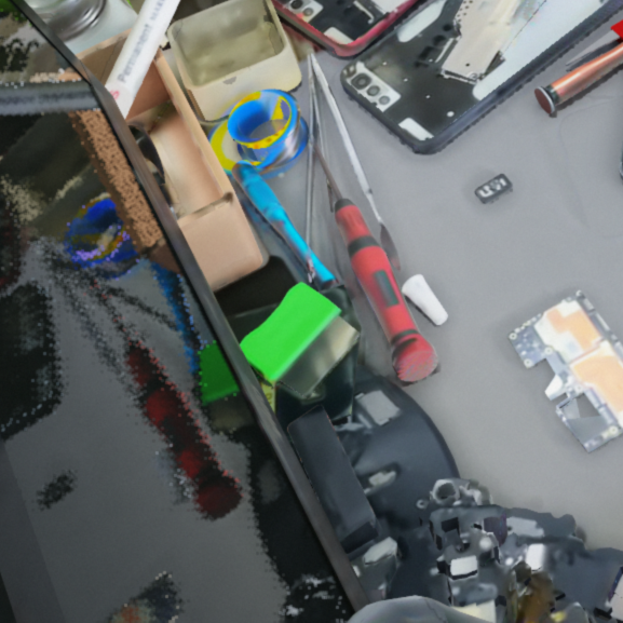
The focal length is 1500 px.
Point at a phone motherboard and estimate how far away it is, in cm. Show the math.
Pixel: (570, 343)
Edges: (547, 395), (622, 345)
Span in pixels = sqrt((622 - 547)^2 + (395 - 345)^2) = 90 px
Physical span ≈ 3.7 cm
Depth = focal length * physical span / span in pixels = 1500 * 3.7 / 90 = 61.7 cm
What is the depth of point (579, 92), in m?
0.70
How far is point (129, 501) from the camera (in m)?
0.33
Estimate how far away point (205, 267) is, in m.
0.66
